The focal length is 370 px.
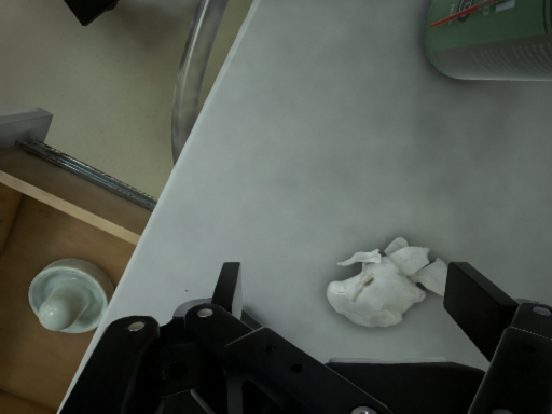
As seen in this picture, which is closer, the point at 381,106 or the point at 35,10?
the point at 381,106

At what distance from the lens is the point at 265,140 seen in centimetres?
27.4

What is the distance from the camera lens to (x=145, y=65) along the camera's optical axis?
1.062 m

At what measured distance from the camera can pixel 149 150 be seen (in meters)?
1.141

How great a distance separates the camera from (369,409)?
68mm

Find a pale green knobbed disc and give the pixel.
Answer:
[78,306]

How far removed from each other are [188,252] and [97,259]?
0.804 ft

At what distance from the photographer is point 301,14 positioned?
0.247 metres

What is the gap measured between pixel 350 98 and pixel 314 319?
18.5 centimetres

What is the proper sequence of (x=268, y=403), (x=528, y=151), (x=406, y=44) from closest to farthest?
(x=268, y=403)
(x=406, y=44)
(x=528, y=151)

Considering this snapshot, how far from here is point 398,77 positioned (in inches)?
10.26

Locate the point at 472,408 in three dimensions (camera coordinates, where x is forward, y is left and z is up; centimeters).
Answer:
(7.0, -3.7, -3.7)

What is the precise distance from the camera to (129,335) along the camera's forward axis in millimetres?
98

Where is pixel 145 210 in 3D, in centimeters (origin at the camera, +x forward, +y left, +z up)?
(42.9, 15.0, -0.4)

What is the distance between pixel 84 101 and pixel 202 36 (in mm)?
929

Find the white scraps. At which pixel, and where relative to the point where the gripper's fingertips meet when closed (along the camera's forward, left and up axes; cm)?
(371, 306), offset (12.3, -4.6, -4.9)

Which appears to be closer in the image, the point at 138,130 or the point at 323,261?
the point at 323,261

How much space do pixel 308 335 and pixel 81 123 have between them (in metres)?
1.054

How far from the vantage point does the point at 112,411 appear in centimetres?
7.3
